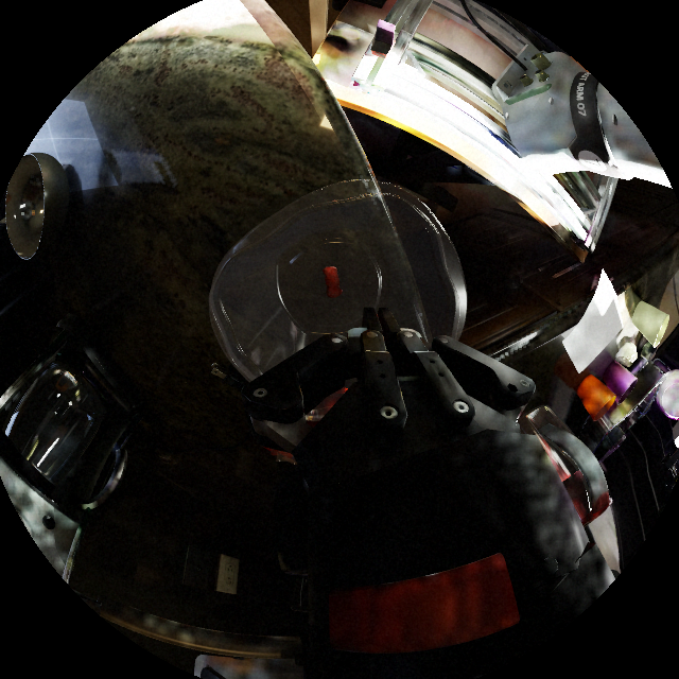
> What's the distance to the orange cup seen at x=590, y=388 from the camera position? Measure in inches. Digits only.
13.3
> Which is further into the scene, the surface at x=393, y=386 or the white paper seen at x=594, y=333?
white paper seen at x=594, y=333
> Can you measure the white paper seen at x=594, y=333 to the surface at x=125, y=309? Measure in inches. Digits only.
28.7
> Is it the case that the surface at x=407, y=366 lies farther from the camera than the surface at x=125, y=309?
no
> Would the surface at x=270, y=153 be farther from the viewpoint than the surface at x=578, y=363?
no
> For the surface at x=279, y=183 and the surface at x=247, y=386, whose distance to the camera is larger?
surface at x=279, y=183
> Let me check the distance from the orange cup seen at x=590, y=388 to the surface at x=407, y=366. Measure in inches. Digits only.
21.9
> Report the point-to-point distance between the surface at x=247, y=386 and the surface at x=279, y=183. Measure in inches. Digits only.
6.9
